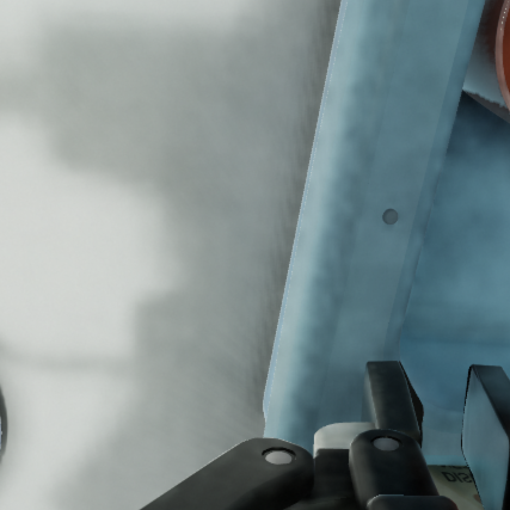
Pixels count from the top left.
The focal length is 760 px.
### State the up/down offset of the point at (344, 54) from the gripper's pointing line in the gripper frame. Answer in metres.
0.074 up

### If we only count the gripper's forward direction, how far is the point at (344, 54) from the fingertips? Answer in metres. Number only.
0.029

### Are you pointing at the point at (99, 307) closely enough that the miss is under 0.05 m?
No.

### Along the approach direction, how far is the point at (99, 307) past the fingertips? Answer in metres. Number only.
0.101

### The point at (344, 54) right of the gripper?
No.

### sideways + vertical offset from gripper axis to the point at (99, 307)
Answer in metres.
0.102 left / 0.012 down

